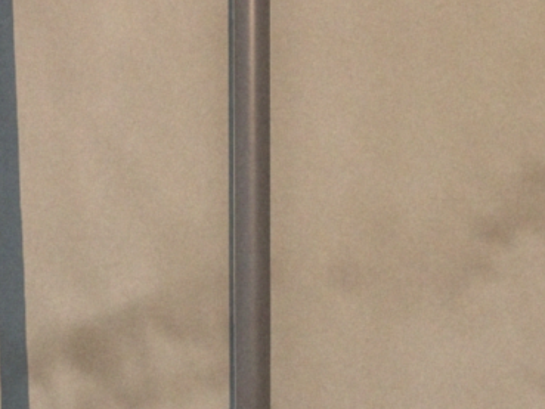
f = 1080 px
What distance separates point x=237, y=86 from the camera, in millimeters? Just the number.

183

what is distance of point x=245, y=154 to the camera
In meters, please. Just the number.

0.183

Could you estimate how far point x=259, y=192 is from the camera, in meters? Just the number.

0.183

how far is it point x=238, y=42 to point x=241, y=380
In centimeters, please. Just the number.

5.8

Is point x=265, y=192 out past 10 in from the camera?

Nope.

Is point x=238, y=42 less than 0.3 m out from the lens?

Yep.

